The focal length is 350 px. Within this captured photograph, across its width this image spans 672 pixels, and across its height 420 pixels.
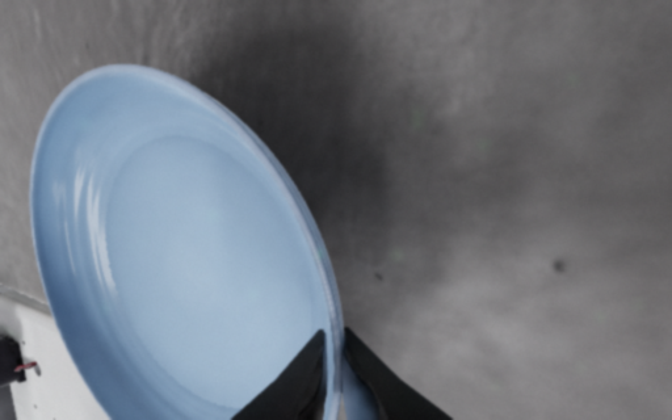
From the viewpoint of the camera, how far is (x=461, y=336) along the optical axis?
16.8cm

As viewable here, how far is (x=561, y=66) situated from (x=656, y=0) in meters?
0.03

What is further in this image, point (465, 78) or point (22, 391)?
point (22, 391)

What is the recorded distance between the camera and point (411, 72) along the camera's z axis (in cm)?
15.8

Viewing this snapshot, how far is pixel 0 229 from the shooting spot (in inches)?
16.41

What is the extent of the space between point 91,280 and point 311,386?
187 mm

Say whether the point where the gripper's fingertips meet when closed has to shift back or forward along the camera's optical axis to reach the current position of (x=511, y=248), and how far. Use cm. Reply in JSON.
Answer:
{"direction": "forward", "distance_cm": 2.3}

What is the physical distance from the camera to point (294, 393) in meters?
0.08

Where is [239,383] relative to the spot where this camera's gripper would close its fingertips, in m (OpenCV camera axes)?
(-0.049, 0.038, 0.049)

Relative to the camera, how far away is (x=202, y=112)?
139 millimetres

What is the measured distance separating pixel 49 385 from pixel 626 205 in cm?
58.2

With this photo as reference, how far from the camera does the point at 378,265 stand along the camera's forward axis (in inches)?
7.21

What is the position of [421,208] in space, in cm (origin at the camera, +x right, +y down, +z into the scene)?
(4.1, -0.1, 16.6)

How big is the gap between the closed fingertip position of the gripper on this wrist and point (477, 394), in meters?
0.09

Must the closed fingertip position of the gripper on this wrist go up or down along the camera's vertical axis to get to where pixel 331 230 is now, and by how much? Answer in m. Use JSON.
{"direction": "up", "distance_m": 0.039}

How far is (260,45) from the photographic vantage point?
0.19 m

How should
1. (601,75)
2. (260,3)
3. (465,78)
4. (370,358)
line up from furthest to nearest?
(260,3) → (465,78) → (601,75) → (370,358)

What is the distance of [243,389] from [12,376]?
1.530 ft

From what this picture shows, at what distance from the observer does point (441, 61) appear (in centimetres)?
15.1

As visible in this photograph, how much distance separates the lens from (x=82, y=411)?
1.266ft

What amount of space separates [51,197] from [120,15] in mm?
142

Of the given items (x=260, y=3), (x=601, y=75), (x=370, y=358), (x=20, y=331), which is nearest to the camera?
(x=370, y=358)

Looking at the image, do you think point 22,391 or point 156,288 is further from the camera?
point 22,391

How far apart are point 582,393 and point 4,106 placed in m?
0.53

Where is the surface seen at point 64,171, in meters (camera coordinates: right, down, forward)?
(-0.147, -0.021, 0.187)

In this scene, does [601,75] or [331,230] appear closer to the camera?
[601,75]

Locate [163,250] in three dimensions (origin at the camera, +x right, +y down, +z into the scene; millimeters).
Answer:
(-92, 21, 183)
